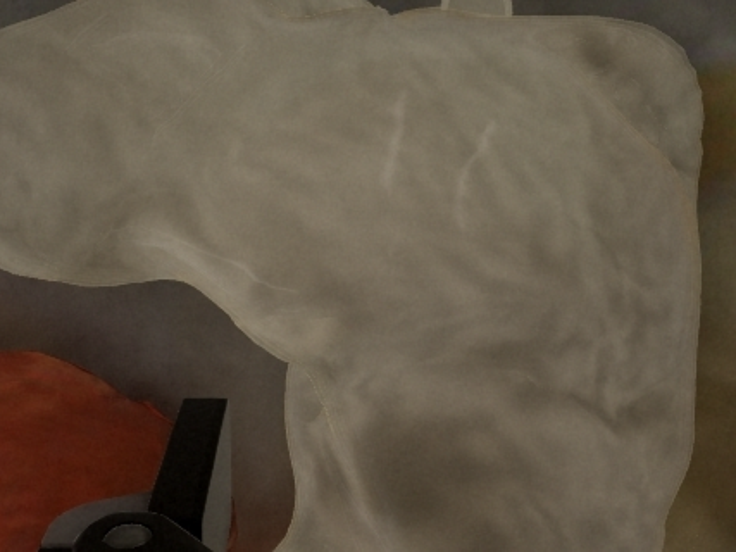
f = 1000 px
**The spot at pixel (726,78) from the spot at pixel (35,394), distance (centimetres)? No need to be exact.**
14

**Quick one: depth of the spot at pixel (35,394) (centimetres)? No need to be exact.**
17

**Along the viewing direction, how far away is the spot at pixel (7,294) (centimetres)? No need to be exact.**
21

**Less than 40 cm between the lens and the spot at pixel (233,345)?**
Yep

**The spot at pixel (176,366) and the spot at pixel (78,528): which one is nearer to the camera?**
spot at pixel (78,528)

